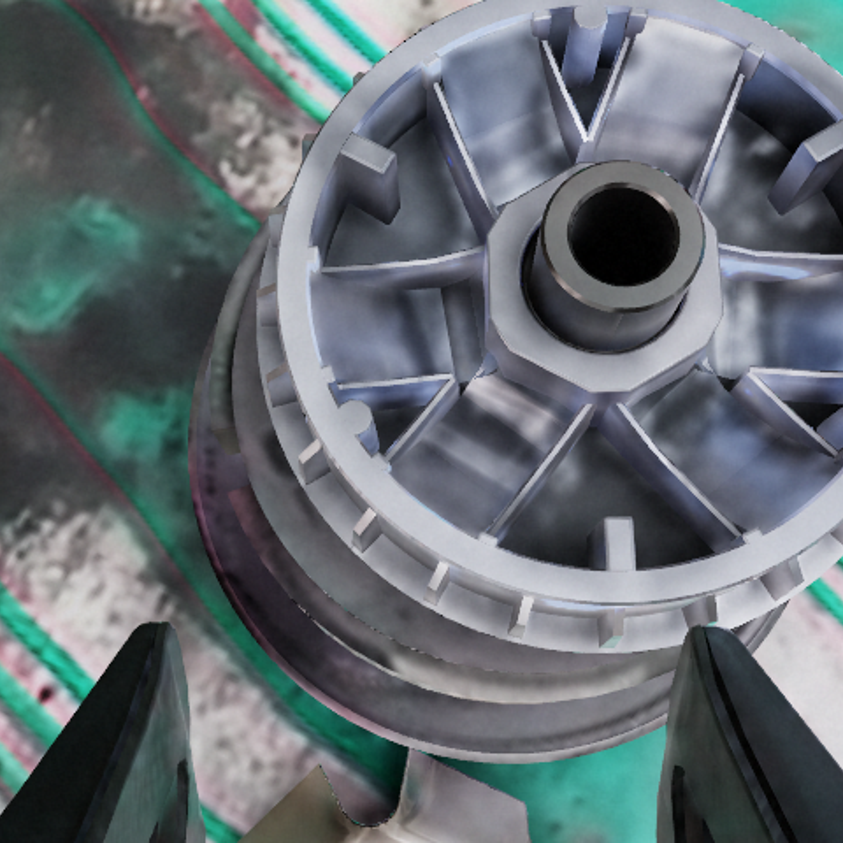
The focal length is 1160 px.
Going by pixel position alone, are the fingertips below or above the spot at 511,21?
Below

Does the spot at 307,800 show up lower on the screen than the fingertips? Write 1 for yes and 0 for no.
1

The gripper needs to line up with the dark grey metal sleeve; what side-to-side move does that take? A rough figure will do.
4 cm to the right

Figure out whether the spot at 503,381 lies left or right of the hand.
Right

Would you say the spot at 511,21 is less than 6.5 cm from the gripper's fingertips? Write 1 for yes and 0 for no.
0

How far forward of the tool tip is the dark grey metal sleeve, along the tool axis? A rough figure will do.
10 cm

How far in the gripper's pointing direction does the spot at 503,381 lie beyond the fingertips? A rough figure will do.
9 cm

